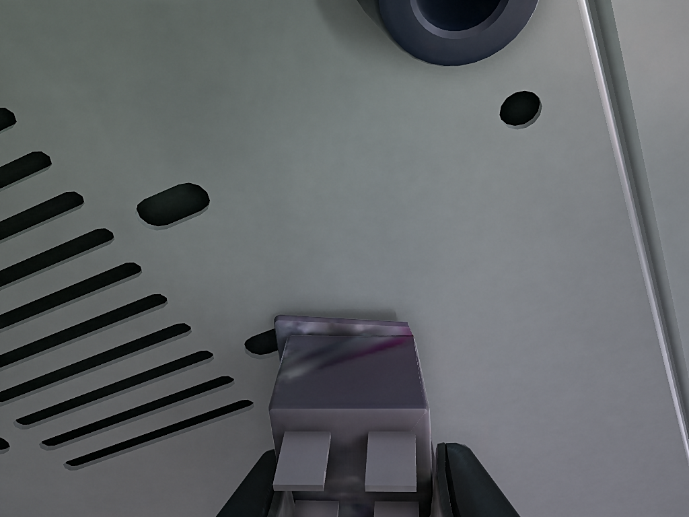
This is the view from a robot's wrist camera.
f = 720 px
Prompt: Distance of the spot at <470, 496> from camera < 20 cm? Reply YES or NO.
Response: YES

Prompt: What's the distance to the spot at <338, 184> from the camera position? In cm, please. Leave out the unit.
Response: 8.6

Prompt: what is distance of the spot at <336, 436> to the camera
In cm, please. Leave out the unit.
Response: 8.4

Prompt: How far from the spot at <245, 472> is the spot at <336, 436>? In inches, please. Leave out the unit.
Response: 1.7

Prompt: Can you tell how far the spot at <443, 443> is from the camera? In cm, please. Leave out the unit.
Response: 9.3

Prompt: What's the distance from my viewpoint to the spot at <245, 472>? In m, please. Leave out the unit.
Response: 0.121

